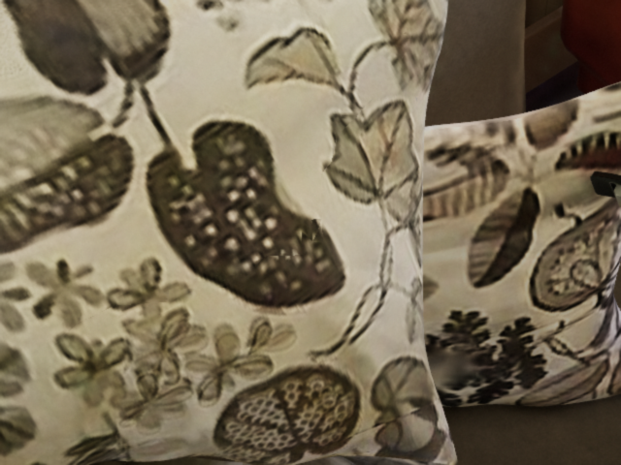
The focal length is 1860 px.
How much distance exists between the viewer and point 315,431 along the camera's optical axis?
140.2cm

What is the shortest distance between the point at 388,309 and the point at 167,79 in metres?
0.243

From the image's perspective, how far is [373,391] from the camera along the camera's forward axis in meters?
1.417

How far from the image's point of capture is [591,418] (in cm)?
174.5

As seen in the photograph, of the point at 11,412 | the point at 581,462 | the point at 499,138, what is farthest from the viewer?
the point at 581,462

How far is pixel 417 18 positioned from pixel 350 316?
0.806 feet

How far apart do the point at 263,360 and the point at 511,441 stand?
0.440 meters

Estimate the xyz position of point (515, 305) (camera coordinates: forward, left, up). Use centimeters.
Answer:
(162.6, -17.9, -6.4)

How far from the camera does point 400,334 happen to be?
143.0cm

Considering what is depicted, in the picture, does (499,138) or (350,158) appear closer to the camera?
(350,158)

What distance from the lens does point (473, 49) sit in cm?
183.7

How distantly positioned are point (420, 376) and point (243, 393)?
0.512 feet

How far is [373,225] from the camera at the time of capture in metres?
1.411

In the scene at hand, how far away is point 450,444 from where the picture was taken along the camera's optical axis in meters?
1.481

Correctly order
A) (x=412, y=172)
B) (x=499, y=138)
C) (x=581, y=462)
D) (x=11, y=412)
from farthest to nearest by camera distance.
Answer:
1. (x=581, y=462)
2. (x=499, y=138)
3. (x=412, y=172)
4. (x=11, y=412)

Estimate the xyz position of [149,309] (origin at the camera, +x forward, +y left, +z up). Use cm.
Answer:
(134.0, 11.6, -5.6)

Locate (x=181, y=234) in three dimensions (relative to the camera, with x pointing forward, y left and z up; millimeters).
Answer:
(1345, 93, -2)

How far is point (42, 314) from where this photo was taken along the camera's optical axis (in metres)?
1.332

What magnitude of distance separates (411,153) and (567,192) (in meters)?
0.194

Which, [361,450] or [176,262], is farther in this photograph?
[361,450]

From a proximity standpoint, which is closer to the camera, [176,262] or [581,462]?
[176,262]

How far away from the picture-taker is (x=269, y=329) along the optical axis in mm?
1364

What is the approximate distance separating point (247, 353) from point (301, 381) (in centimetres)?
4.8
